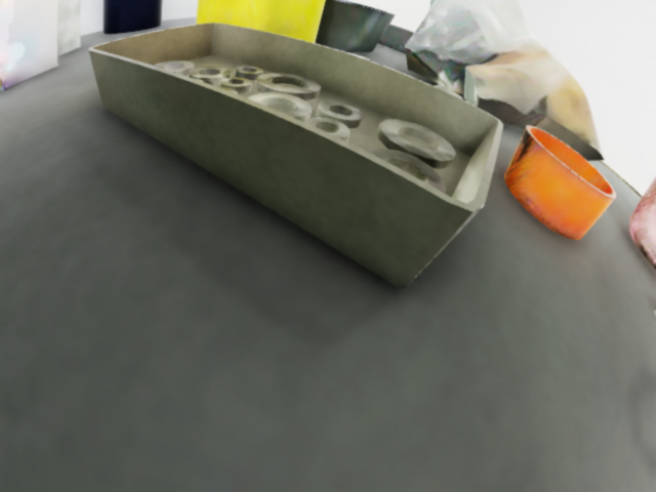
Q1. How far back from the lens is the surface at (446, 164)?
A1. About 3.7 inches

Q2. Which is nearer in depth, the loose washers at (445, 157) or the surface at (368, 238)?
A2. The surface at (368, 238)

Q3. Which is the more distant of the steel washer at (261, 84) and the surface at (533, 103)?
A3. The surface at (533, 103)

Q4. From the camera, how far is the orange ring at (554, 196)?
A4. About 3.8 inches

